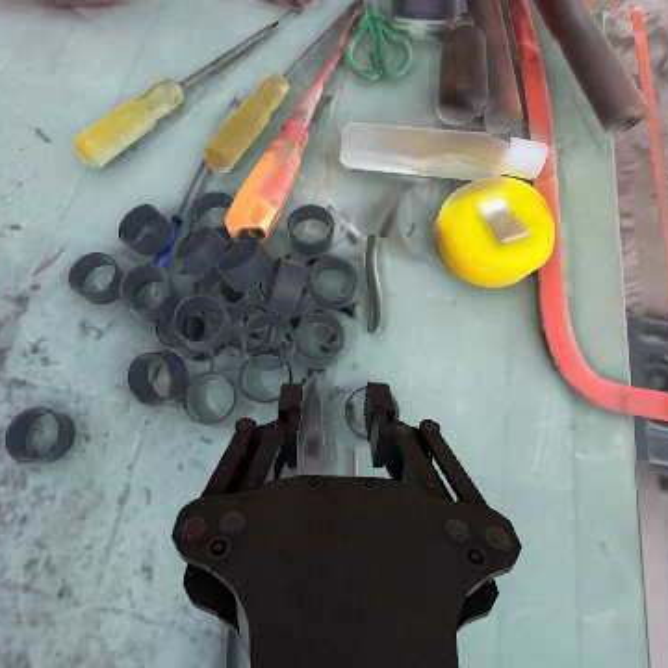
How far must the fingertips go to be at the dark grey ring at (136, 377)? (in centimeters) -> 12.2 cm.
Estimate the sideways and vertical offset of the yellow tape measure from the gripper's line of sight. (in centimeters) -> 8.9 cm right, then 4.7 cm up.
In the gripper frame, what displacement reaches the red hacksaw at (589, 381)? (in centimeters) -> 14.7 cm right, then 3.1 cm down, then 5.1 cm forward.
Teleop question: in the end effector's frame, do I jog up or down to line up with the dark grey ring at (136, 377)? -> Down.
